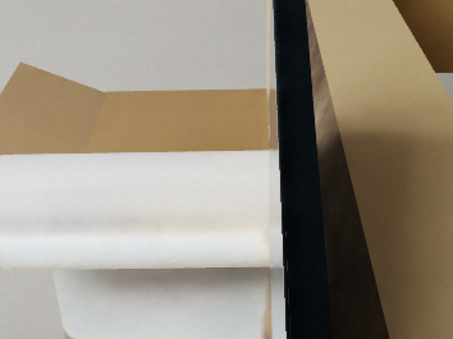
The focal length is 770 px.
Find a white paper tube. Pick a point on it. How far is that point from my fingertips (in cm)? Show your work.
Where the fingertips would meet: pixel (275, 188), depth ~ 8.6 cm
White paper tube: pixel (213, 188), depth ~ 28.7 cm
Ahead = object depth - fingertip depth = 28.7 - 8.6 = 20.1 cm
Right of the fingertips ~ -1.6 cm
Down from the fingertips ~ -1.4 cm
Distance = sqrt(ahead**2 + right**2 + down**2) = sqrt(20.1**2 + (-1.6)**2 + (-1.4)**2) = 20.2 cm
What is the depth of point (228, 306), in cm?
36.0
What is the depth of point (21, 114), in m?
0.43
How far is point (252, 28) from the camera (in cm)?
121.3
